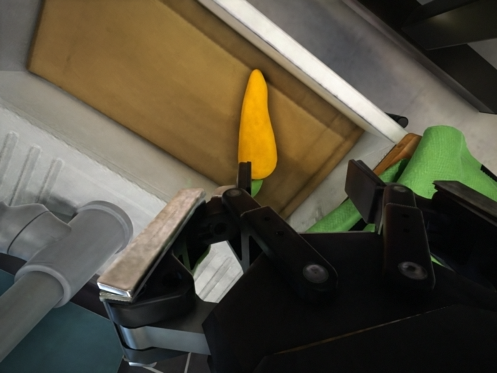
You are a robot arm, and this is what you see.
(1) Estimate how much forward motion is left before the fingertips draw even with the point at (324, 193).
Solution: approximately 89 millimetres
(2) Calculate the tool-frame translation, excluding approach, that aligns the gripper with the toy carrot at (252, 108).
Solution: left 27 millimetres; up 18 millimetres
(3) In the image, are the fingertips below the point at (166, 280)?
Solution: nope
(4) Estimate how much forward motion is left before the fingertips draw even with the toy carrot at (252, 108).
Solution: approximately 106 millimetres
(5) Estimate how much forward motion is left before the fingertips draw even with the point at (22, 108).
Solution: approximately 73 millimetres
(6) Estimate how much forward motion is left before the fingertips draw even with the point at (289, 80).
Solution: approximately 129 millimetres
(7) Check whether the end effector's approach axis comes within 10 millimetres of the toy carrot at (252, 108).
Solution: nope
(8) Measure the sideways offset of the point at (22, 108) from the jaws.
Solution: left 218 millimetres
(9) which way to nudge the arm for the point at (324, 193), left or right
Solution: right
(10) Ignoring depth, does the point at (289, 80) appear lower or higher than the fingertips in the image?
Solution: higher
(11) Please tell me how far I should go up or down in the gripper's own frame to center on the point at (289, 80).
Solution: up 41 millimetres
